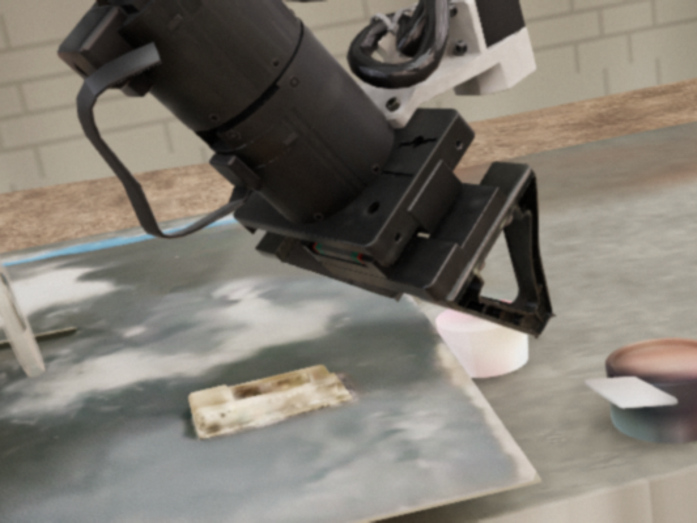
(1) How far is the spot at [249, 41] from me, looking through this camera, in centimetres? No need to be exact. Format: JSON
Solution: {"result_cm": 31}
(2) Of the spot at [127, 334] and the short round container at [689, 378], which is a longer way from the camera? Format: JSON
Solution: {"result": "spot at [127, 334]"}
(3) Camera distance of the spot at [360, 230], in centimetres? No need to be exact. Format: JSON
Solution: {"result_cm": 34}
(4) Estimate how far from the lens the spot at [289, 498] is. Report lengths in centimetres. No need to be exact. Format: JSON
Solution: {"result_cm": 40}
